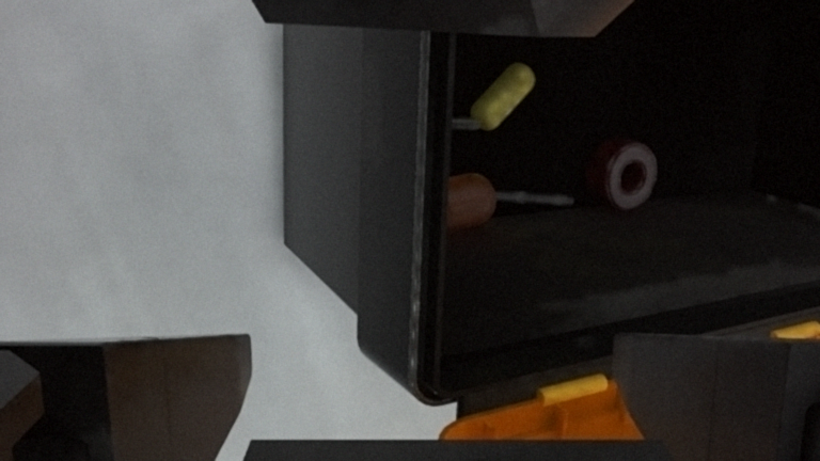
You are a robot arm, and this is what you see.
What's the sideways correction so the jaws line up with the tape roll (m)? Return JSON. Count left as positive.
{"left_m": -0.105}

What planar move lines the claw up with point (341,150), no forward motion (m)? Return JSON. Use signs: + is left and down.
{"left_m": 0.031, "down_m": -0.031}

Which way is point (393,347), left or right of the gripper jaws? Return JSON.
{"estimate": "left"}

